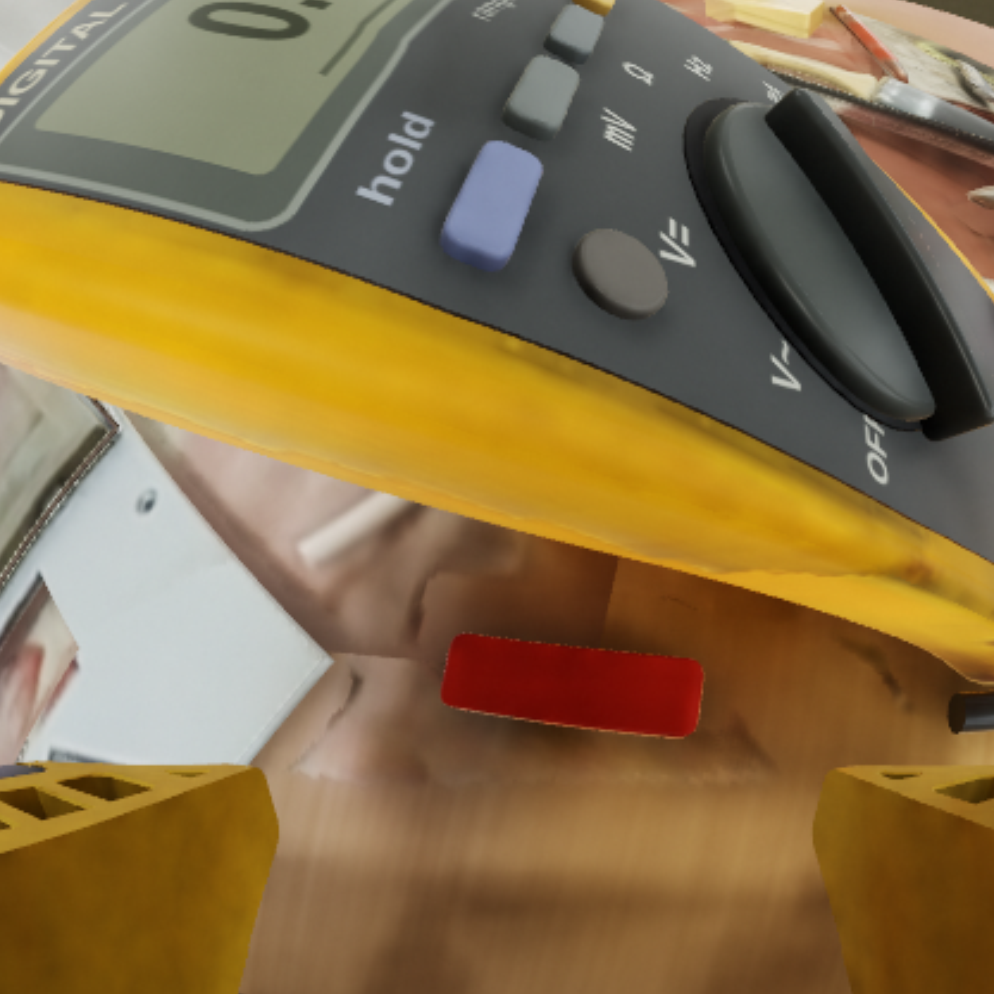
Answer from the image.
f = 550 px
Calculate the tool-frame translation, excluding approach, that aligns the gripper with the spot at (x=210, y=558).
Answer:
To line the gripper up with the spot at (x=210, y=558) in its own frame, it should move 3.8 inches left and 0.9 inches up.
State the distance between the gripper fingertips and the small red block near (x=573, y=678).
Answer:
The small red block near (x=573, y=678) sits 1.4 inches from the gripper's fingertips.
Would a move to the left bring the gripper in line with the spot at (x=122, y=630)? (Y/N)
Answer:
Y.
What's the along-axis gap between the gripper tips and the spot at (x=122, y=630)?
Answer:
Depth-wise, along the approach, the spot at (x=122, y=630) lies in front of the fingers by 2.4 inches.
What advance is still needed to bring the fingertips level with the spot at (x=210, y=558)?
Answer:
For the fingertips to be even with the spot at (x=210, y=558), the arm must advance 2.7 inches.
